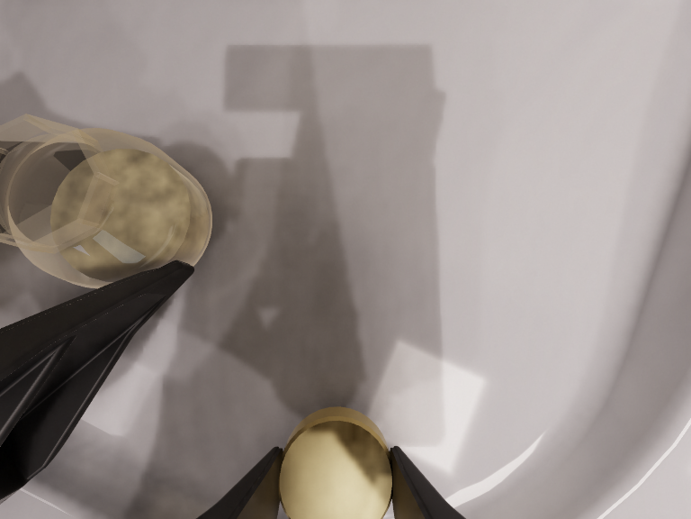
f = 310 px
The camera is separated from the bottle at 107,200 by 74 mm.
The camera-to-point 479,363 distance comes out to 130 mm.
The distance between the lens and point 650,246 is 133 mm.
